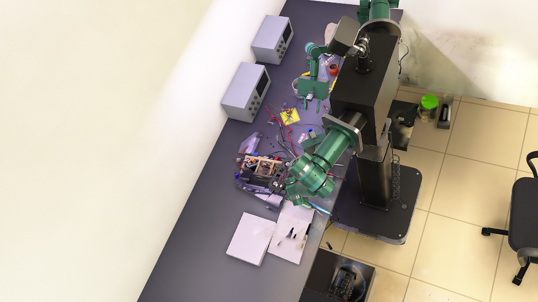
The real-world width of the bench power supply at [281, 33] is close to 0.22 metres.
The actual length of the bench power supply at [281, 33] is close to 0.30 metres.
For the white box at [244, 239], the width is 0.19 metres.
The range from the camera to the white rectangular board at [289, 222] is 2.21 metres.
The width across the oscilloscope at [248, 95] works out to 0.22 metres.
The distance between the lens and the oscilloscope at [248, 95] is 2.47 metres.
